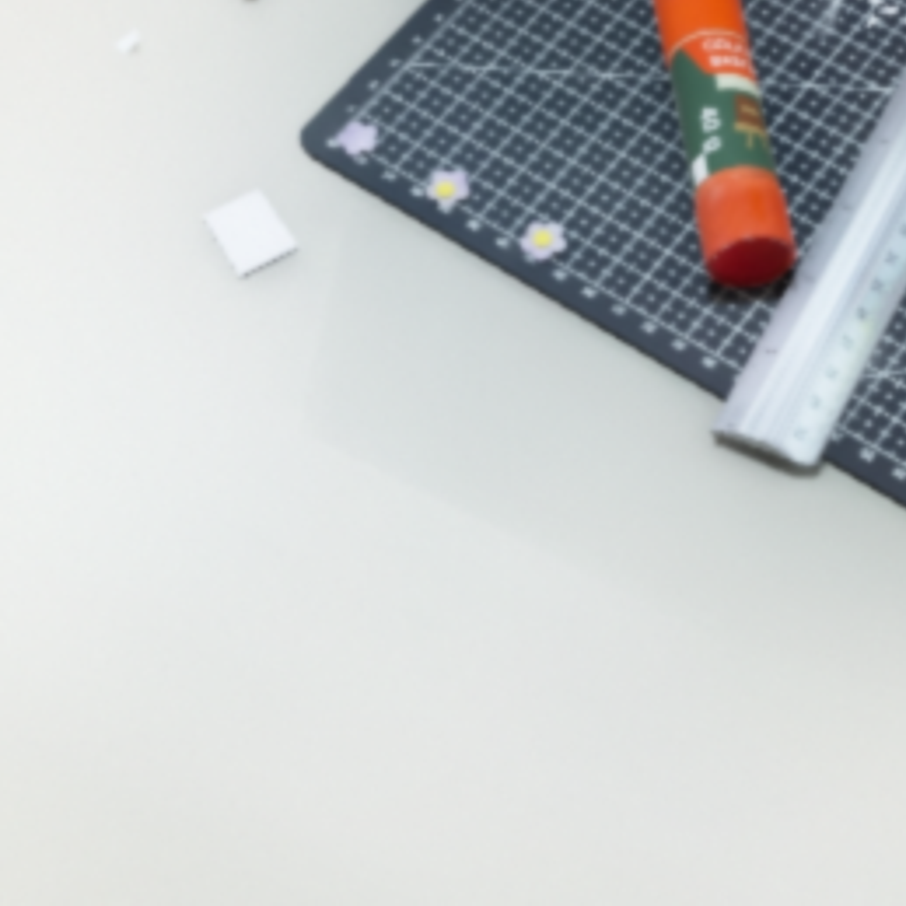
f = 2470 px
The length of the orange glue stick at column 750, row 246 is about 2.9 in.
A grasp on the orange glue stick at column 750, row 246 requires a jaw opening of about 0.9 in.
The real-world distance between the silver ruler at column 820, row 341 and the orange glue stick at column 750, row 246 is approximately 1.2 in.
